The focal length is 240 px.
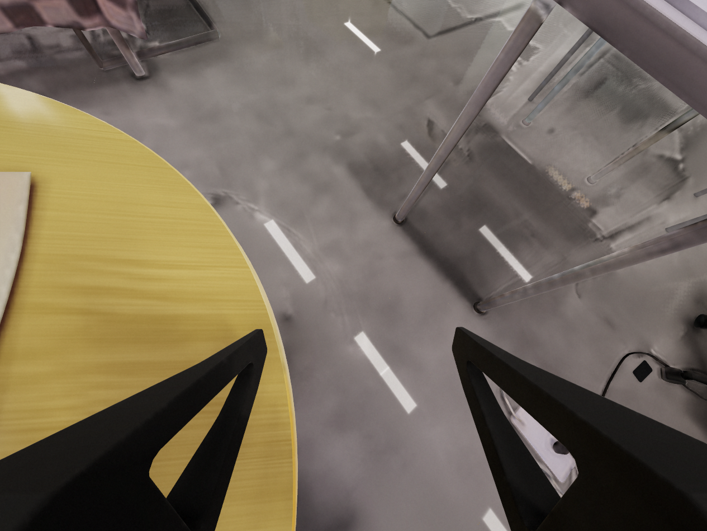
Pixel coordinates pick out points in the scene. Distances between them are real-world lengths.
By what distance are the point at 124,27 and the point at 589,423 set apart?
1600 mm

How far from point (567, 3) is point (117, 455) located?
0.645m

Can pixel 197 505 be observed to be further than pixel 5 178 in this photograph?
No

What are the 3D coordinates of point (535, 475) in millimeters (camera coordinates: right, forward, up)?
(59, 77, -68)

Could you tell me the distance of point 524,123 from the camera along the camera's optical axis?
1.442 metres

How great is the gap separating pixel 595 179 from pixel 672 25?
142.5 cm

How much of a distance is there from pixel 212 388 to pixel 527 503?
103mm

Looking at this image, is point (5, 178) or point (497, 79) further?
point (497, 79)

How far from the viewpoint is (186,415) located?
64mm

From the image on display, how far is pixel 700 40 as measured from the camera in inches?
11.87

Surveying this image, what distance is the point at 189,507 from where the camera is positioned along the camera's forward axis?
0.073m

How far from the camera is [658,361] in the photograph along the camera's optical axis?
1.042 m

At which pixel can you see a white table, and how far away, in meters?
(634, 25), 0.325 meters

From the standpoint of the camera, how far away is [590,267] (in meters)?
0.571

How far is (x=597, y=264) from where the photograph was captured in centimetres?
55.8

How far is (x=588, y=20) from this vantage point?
13.82 inches

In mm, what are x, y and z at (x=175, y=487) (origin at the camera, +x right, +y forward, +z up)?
(-57, 77, -71)

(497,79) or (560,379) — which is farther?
(497,79)
